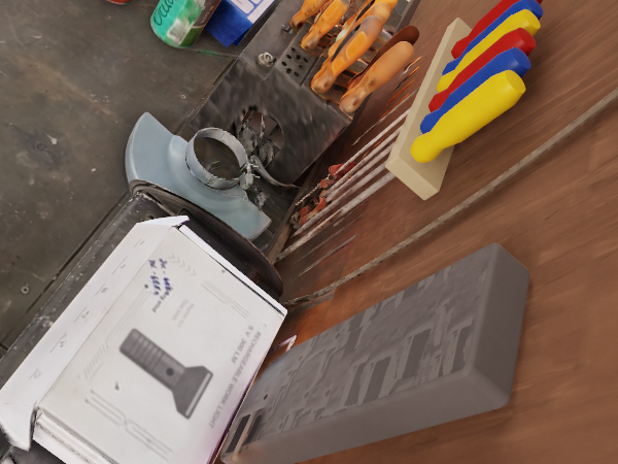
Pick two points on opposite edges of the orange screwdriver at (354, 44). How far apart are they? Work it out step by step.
Physical size ≈ 10.1 cm
Edges: (313, 87), (380, 19)
Size in the image = sqrt((380 - 313)^2 + (87 - 19)^2) = 95 px
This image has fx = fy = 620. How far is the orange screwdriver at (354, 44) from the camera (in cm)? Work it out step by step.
Distance from the camera = focal length * physical size / size in the image = 620 * 10.1 / 95 = 65.9 cm
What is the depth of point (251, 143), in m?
0.770
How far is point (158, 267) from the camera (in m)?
0.452
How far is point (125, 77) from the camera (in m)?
0.756
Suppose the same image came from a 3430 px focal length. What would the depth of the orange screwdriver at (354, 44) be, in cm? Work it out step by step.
Distance from the camera = focal length * physical size / size in the image = 3430 * 10.1 / 95 = 364.7 cm
